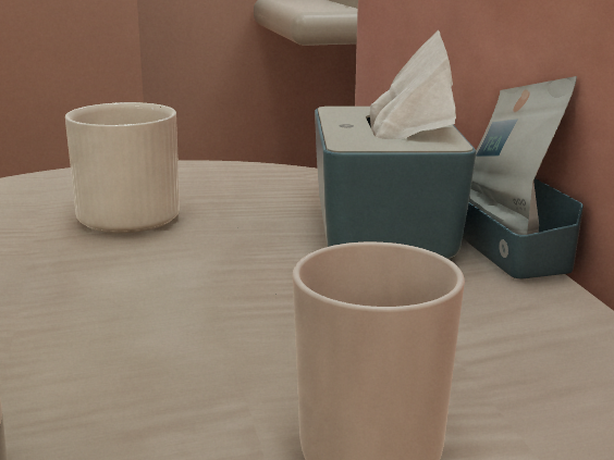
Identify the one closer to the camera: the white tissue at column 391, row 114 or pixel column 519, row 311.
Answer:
pixel column 519, row 311
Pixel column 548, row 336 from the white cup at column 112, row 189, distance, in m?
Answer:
0.360
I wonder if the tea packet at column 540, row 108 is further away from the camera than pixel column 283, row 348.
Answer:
Yes.
